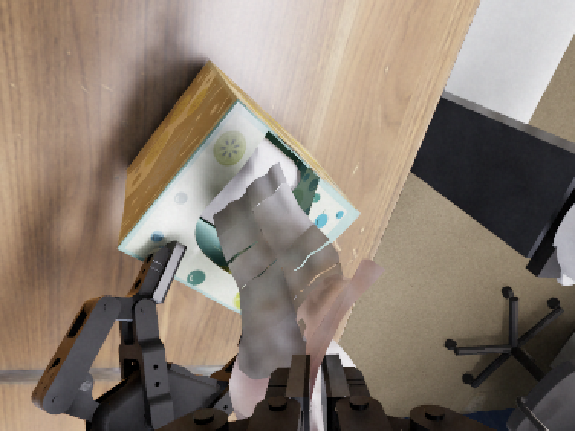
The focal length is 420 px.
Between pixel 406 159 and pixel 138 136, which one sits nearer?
pixel 138 136

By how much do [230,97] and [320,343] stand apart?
0.506ft

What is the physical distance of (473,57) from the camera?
38.06 inches

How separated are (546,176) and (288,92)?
38.3cm

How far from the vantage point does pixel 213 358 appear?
484 mm

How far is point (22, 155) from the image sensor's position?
33.8cm

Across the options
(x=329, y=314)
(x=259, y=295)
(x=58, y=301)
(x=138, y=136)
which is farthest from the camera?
(x=58, y=301)

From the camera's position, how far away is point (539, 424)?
1.501m

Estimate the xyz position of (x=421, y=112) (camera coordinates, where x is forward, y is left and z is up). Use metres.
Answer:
(0.414, -0.128, 0.095)

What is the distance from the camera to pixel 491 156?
0.640 metres

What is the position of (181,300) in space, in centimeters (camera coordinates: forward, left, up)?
(43.5, 10.9, -8.9)

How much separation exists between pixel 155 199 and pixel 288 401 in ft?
0.550

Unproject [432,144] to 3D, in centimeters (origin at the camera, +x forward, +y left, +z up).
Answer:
(77.6, -26.1, 12.3)

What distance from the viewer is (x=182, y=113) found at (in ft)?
1.029

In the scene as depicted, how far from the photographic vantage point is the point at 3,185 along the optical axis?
34.4 centimetres

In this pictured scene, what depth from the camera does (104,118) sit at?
1.124ft

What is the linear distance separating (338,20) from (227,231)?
0.207m

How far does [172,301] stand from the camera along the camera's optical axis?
0.433 meters

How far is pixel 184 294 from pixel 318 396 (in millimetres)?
301

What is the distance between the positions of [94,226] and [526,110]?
3.495ft

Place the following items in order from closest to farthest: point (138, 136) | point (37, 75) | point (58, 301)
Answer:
point (37, 75) → point (138, 136) → point (58, 301)

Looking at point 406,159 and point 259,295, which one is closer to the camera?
point 259,295

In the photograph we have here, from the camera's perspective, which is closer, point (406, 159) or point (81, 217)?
point (81, 217)
